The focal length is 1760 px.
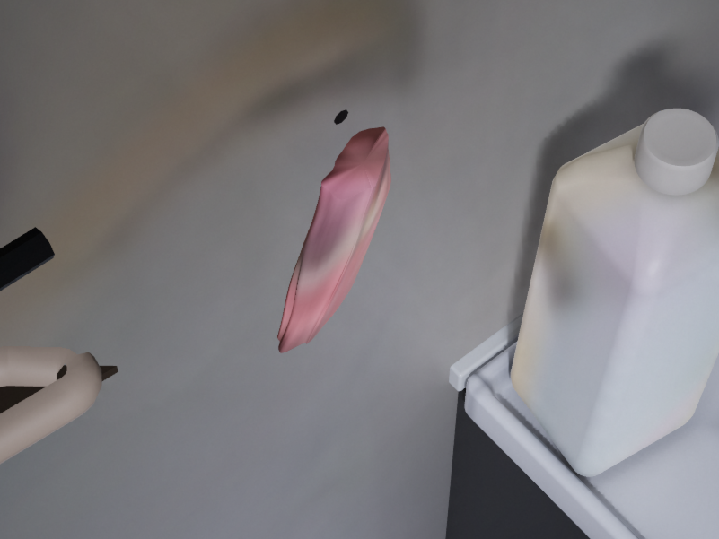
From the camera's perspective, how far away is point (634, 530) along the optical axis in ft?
3.163

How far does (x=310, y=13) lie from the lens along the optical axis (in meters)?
0.667

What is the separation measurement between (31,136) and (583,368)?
1.262ft

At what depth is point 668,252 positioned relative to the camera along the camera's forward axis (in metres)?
0.804

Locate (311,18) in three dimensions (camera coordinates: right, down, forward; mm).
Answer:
(-18, -95, 670)

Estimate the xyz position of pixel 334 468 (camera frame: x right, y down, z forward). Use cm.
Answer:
(-1.4, 11.2, 99.5)

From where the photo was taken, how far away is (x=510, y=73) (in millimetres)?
811

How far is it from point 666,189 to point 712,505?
247 mm

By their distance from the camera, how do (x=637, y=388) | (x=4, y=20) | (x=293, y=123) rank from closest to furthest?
1. (x=4, y=20)
2. (x=293, y=123)
3. (x=637, y=388)

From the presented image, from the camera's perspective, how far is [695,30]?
918mm

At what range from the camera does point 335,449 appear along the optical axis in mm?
977

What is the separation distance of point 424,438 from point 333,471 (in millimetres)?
82

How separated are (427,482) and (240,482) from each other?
224mm

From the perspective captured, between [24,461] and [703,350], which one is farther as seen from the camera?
[703,350]

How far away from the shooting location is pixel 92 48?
0.595 metres

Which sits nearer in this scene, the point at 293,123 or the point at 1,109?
the point at 1,109

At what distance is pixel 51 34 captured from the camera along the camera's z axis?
0.576m
